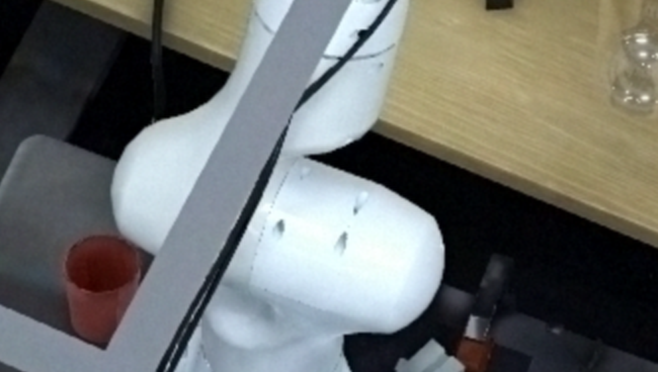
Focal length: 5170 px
The spot at [396, 319] is how far from the camera? No need to be exact.

approximately 3.8 meters

How far away does the clear carafe seen at [645, 12] sit from the point where this was shot? No need to be exact.

approximately 4.1 meters

What's the spatial distance between the clear carafe seen at [645, 12] and the spot at [380, 88]? No need to be exact.

approximately 0.4 meters

